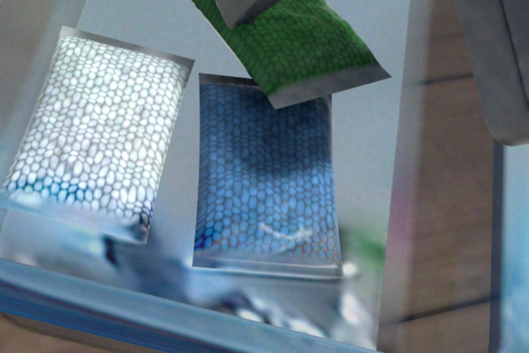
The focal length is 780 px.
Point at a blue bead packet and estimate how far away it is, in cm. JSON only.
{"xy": [245, 223], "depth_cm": 22.8}
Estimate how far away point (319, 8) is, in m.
0.260
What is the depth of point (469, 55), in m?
0.150
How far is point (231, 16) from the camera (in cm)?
22.3
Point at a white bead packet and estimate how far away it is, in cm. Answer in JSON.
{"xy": [69, 171], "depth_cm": 22.7}
